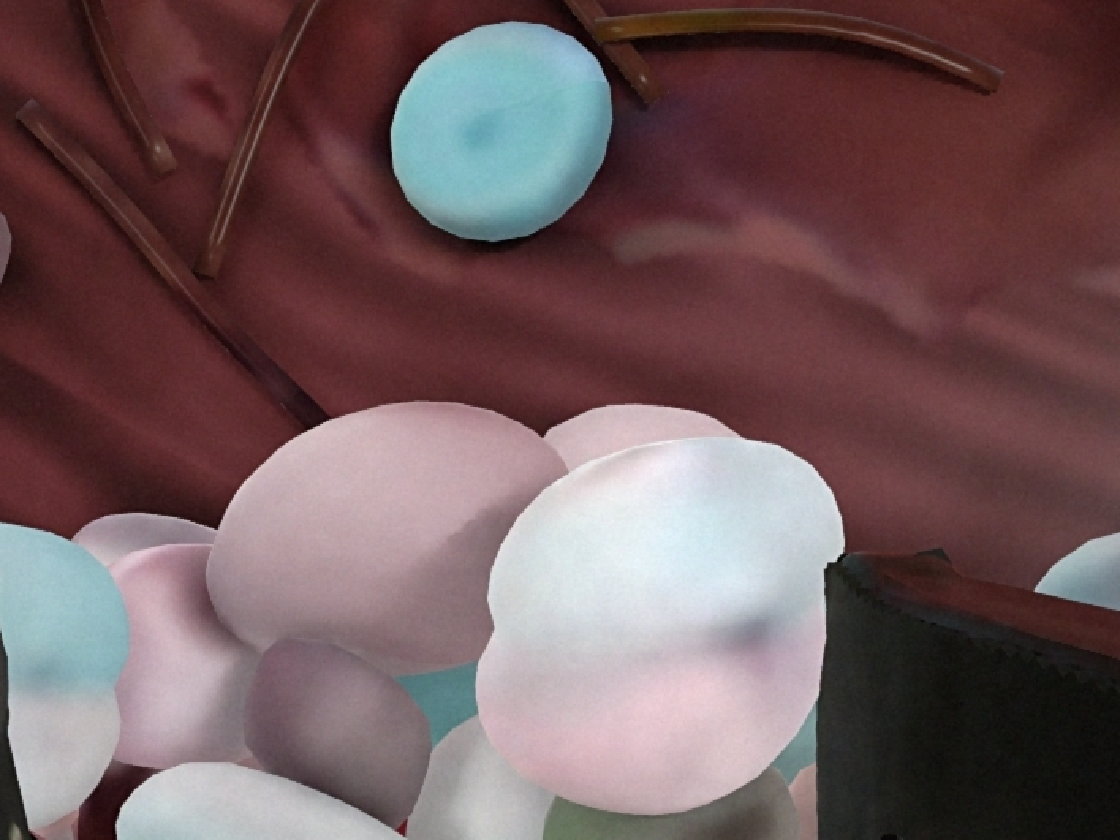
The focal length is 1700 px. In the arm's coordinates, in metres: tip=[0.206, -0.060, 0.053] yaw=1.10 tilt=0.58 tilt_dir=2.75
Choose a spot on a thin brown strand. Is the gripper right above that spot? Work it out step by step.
Thin brown strand: pixel (837, 21)
Going straight down, the gripper lands at: (491, 740)
Gap right in the picture ≈ 0.042 m
Gap up in the picture ≈ 0.093 m
Picture right, in the arm's axes = (cos(yaw), sin(yaw)) = (cos(1.10), sin(1.10)) = (0.454, 0.891)
Picture up, in the arm's axes = (-sin(yaw), cos(yaw)) = (-0.891, 0.454)
Move = gap right × picture right + gap up × picture up = 0.042 × (0.454, 0.891) + 0.093 × (-0.891, 0.454) = (-0.064, 0.080) m
Goal = tip + move = (0.206, -0.060) + (-0.064, 0.080) = (0.142, 0.020) m
Length of the move = √((-0.064)² + 0.080²) = 0.102 m
Lined up (within 0.02 m)? 0.102 ≥ 0.02, so no
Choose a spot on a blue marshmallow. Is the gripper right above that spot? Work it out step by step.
Blue marshmallow: pixel (541, 127)
Going straight down, the gripper lands at: (491, 740)
Gap right in the picture ≈ 0.004 m
Gap up in the picture ≈ 0.075 m
Picture right, in the arm's axes = (cos(yaw), sin(yaw)) = (cos(1.10), sin(1.10)) = (0.454, 0.891)
Picture up, in the arm's axes = (-sin(yaw), cos(yaw)) = (-0.891, 0.454)
Move = gap right × picture right + gap up × picture up = 0.004 × (0.454, 0.891) + 0.075 × (-0.891, 0.454) = (-0.065, 0.038) m
Goal = tip + move = (0.206, -0.060) + (-0.065, 0.038) = (0.141, -0.022) m
Length of the move = √((-0.065)² + 0.038²) = 0.075 m
Lined up (within 0.02 m)? 0.075 ≥ 0.02, so no
